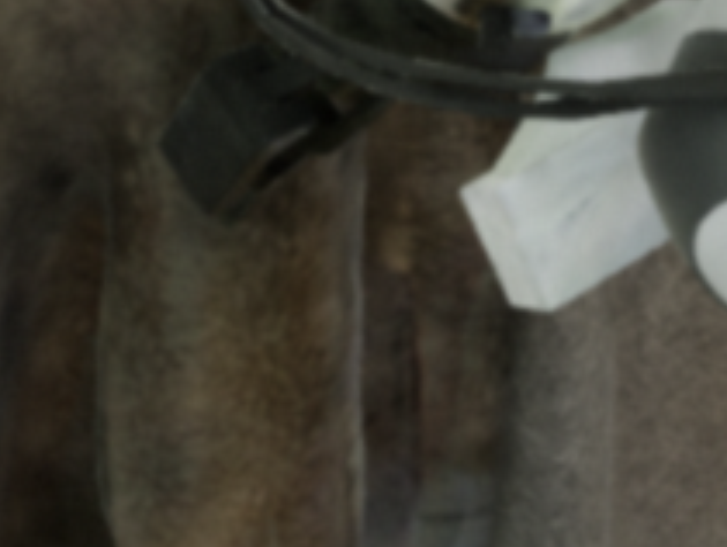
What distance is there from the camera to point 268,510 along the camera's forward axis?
1.692 meters

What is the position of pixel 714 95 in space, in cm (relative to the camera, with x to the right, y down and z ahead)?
(8.5, -4.3, 135.5)

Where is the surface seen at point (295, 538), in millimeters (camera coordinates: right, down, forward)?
(-21, 81, 1706)

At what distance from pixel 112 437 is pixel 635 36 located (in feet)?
0.823

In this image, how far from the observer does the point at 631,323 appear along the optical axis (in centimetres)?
184.2

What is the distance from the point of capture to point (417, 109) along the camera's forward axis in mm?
1743

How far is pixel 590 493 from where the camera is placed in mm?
1834

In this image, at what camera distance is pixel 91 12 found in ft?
5.385

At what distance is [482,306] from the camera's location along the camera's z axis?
1792 millimetres

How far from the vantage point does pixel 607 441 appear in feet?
6.037

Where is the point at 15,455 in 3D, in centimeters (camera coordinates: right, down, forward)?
(-10.9, 5.7, 175.0)

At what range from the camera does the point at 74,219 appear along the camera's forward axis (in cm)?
170.0

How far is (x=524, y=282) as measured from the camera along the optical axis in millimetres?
1485
